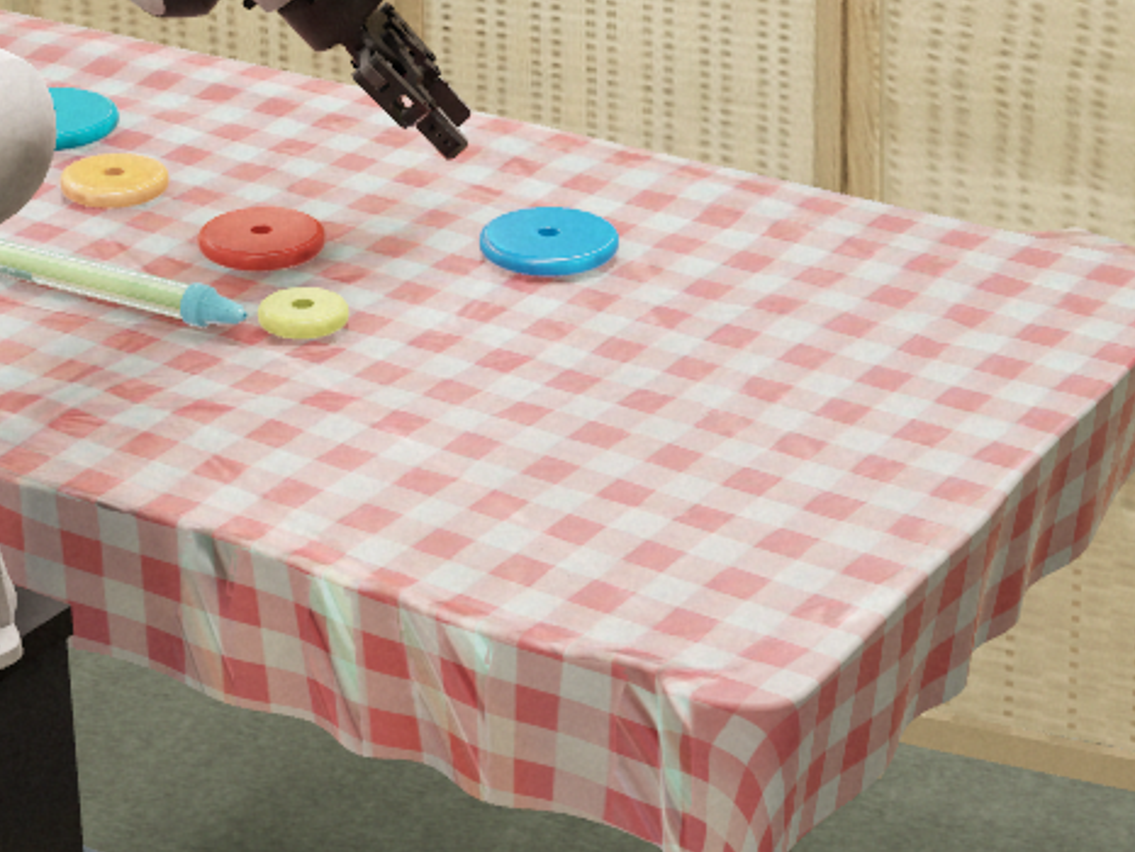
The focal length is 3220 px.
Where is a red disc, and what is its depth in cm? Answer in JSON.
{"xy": [300, 232], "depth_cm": 247.5}
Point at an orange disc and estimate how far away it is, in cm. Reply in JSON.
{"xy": [140, 186], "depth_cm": 255.3}
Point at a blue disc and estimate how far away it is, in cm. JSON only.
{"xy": [580, 232], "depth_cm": 248.0}
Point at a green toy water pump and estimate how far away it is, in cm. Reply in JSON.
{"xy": [8, 264], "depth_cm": 241.0}
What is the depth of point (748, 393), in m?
2.274
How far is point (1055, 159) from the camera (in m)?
2.829
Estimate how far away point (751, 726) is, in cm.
191.5
